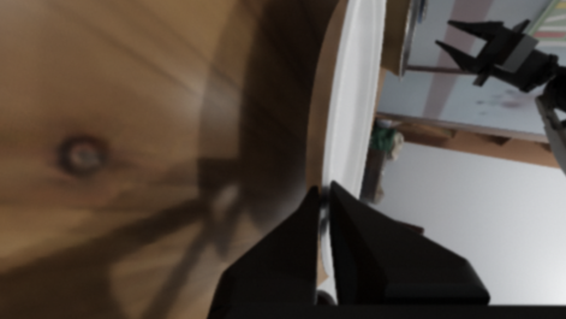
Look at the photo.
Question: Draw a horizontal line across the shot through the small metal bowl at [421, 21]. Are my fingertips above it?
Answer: no

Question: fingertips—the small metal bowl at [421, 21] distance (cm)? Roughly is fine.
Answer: 44 cm

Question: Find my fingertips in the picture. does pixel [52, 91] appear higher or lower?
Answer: higher

